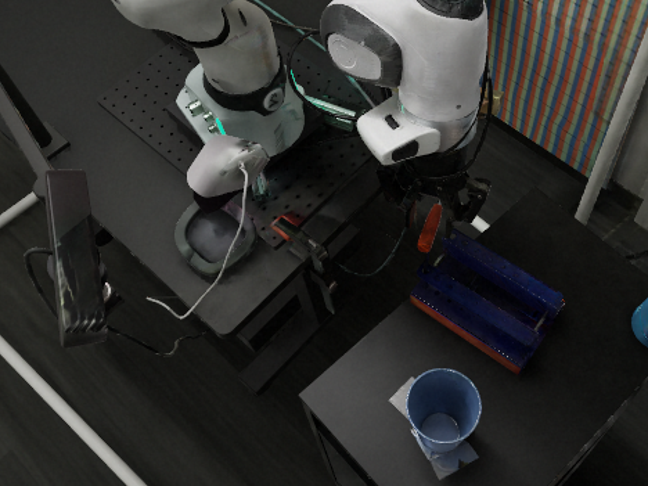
<question>What depth would a depth sensor at the camera report for the blue metal rack at pixel [492, 317]? A rough figure will do.</question>
<answer>About 100 cm</answer>
<question>How far is the spot at [362, 417] located from the blue metal rack at pixel [492, 317]? A rough figure will do.</question>
<answer>About 23 cm</answer>
<question>How far back from the lens is the blue cup at pixel [442, 413]? A rough figure will do.</question>
<answer>About 102 cm</answer>
<question>Which is farther from the spot the photo was taken from, the spot at [50, 337] or the spot at [640, 58]?</question>
<answer>The spot at [50, 337]</answer>
